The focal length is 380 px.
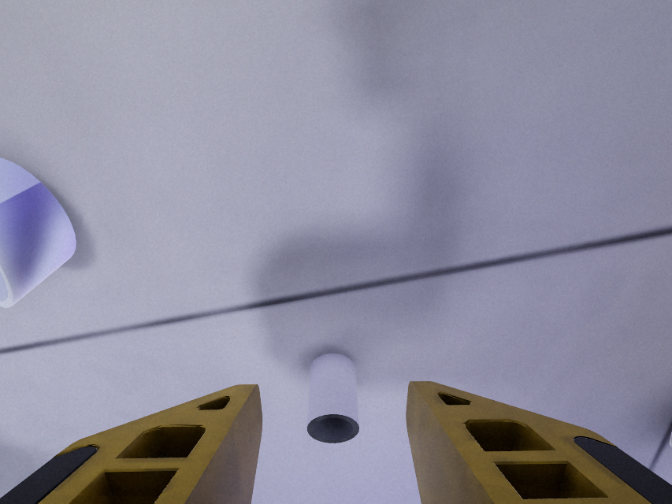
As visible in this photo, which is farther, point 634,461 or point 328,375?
point 328,375

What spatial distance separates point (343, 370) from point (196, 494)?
0.08 m

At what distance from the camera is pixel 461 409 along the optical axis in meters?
0.07

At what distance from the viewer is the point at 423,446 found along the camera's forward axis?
0.265 ft

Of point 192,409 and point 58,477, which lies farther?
point 192,409

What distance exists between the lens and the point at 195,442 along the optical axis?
0.231 feet

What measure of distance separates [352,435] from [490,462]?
7.1 cm

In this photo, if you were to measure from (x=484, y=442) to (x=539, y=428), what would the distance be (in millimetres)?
11

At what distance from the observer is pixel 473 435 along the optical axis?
0.234ft

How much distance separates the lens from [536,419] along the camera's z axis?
0.230 ft

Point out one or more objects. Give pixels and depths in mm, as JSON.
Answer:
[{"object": "cylindrical cap", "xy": [336, 395], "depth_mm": 119}, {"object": "bottle cap", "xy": [25, 222], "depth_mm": 92}]

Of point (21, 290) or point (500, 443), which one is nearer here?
point (500, 443)

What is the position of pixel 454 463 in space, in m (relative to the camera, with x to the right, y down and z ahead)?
(0.019, 0.034, 0.062)

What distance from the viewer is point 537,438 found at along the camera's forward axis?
0.212 ft

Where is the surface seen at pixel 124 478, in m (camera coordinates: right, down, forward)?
(-0.031, 0.034, 0.057)

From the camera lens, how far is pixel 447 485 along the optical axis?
66mm

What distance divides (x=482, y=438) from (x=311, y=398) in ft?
0.21

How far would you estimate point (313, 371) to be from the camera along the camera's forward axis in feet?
0.43
